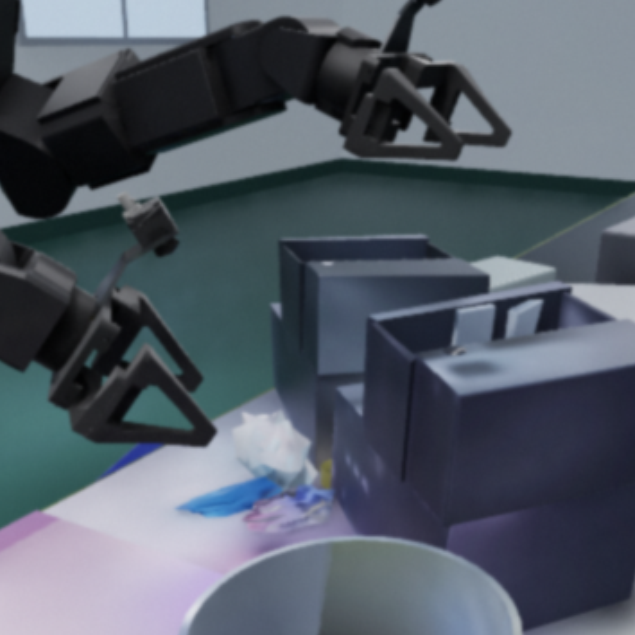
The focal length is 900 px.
distance camera the crumpled white wad at (264, 438)
Answer: 25.3 inches
Okay, the dark case at (548, 470) versus the spot at (74, 169): which one's closer to the camera?
Answer: The dark case at (548, 470)
What's the range from the camera to the spot at (556, 490)?
Answer: 17.5 inches
Which object has the greater depth, the spot at (359, 603) or the spot at (345, 293)?
Answer: The spot at (345, 293)
